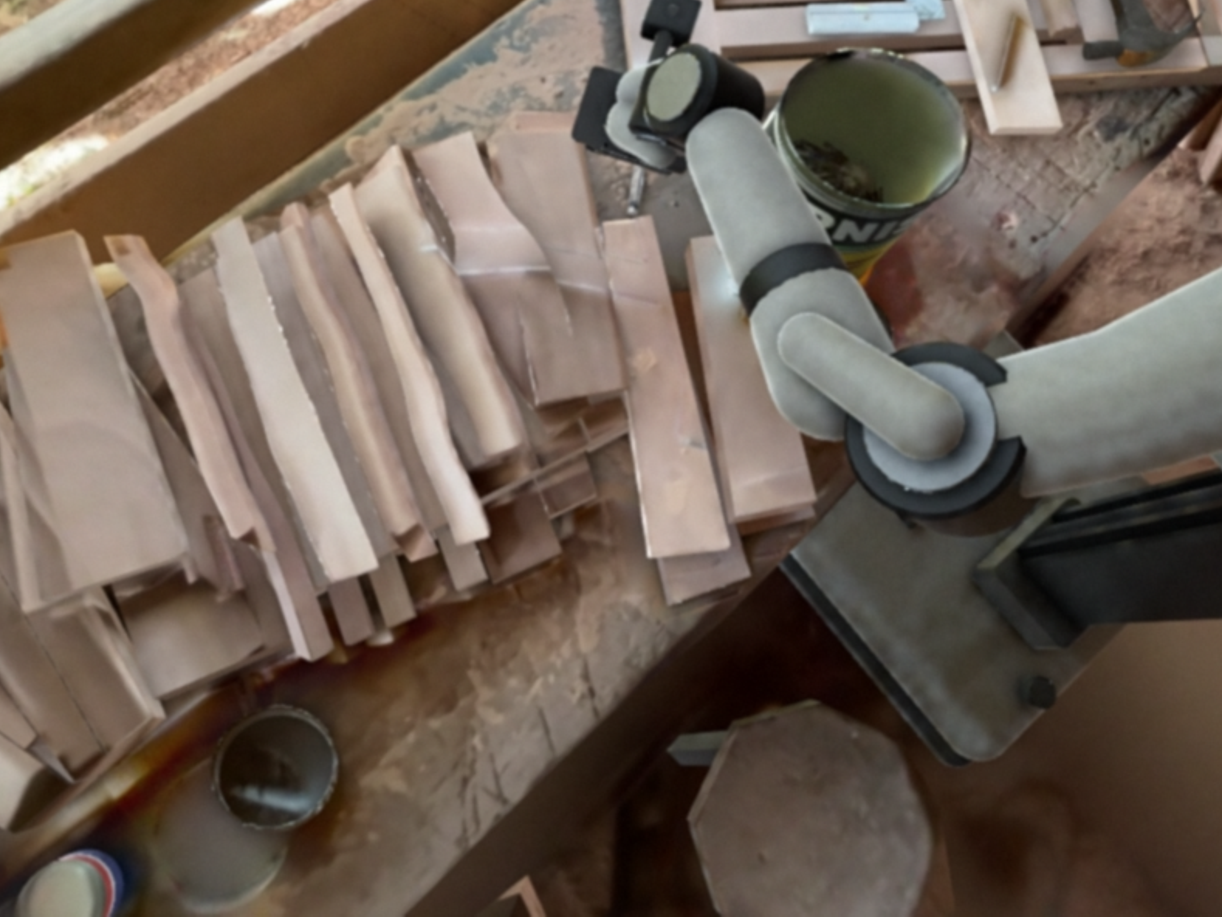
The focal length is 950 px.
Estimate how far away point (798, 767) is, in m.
0.932
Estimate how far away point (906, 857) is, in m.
0.917
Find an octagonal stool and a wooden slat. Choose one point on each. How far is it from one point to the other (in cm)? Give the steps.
Octagonal stool: pixel (812, 849), depth ≈ 91.3 cm
Wooden slat: pixel (454, 177), depth ≈ 89.3 cm
Difference in the image plane ≈ 72.4 cm
Depth difference = 91.3 − 89.3 = 2.0 cm
Total distance = √(difference in the image plane² + depth difference²) = √(72.4² + 2.0²) = 72.4 cm
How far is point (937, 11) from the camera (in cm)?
100.5
